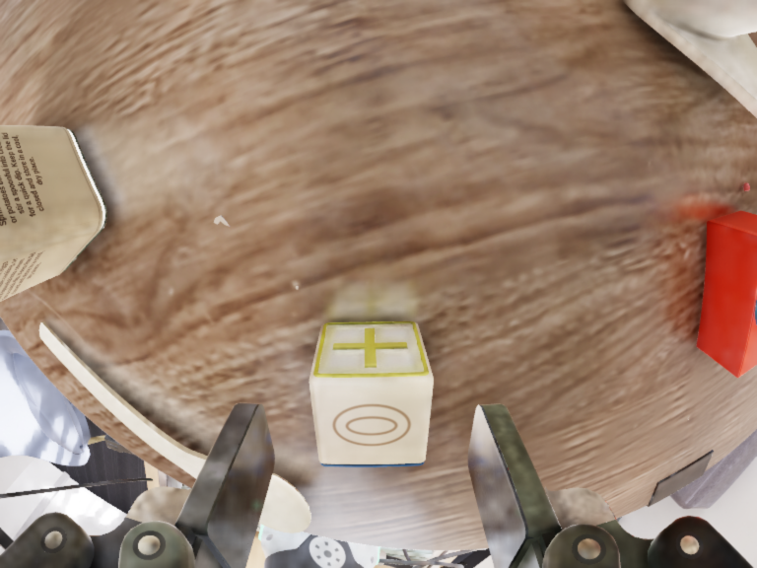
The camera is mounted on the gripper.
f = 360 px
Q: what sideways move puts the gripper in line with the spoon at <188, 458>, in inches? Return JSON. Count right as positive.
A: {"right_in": -2.9}
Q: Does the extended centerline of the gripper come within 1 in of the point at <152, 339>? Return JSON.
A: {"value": false}
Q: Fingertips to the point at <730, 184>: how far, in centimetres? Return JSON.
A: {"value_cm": 16.4}
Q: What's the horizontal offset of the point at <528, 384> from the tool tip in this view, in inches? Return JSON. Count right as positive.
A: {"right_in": 2.2}
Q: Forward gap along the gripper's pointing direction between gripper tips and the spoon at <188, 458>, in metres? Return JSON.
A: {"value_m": 0.019}
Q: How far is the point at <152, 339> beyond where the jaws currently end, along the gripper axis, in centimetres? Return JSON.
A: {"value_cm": 3.0}
